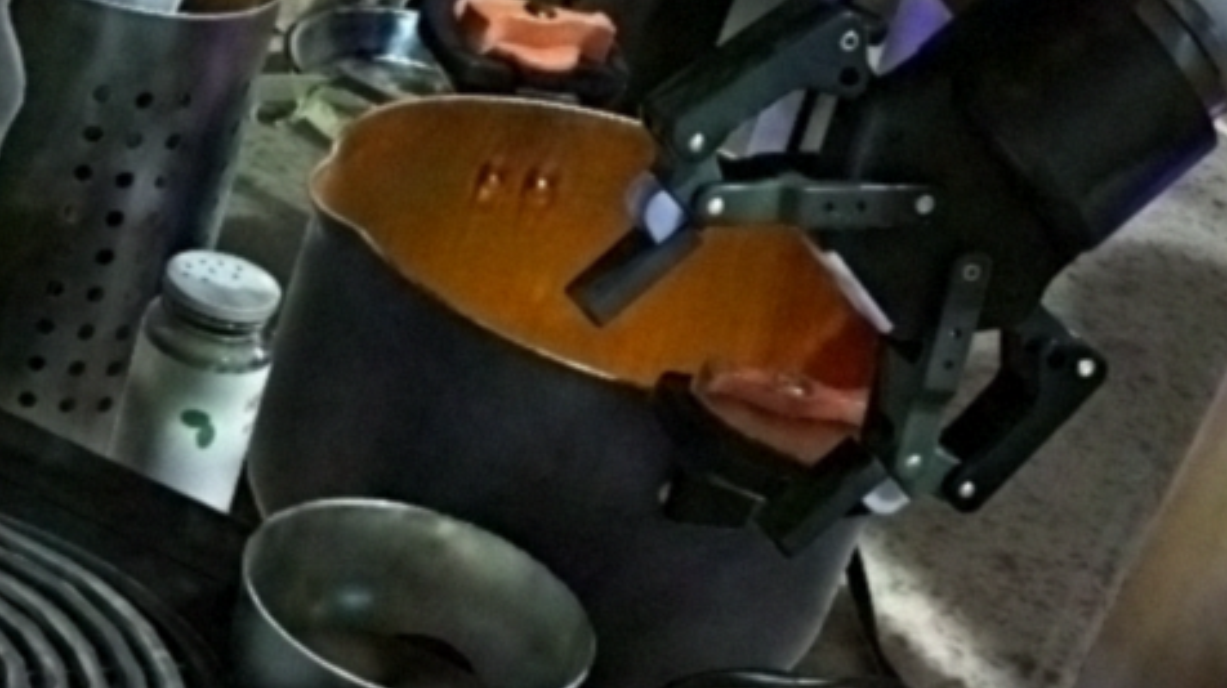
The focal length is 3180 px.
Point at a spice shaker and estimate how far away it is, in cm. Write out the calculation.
Pixel: (212, 336)
Edges: (131, 355), (262, 393)
Size in pixels = √((262 − 131)² + (393 − 355)²) = 136 px
True size ≈ 4.6 cm
Distance = focal length × true size / size in pixels = 3180 × 4.6 / 136 = 107.6 cm
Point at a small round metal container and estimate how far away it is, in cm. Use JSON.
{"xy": [305, 619], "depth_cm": 100.5}
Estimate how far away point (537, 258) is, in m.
1.24
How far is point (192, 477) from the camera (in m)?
1.08
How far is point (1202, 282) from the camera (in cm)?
160.8
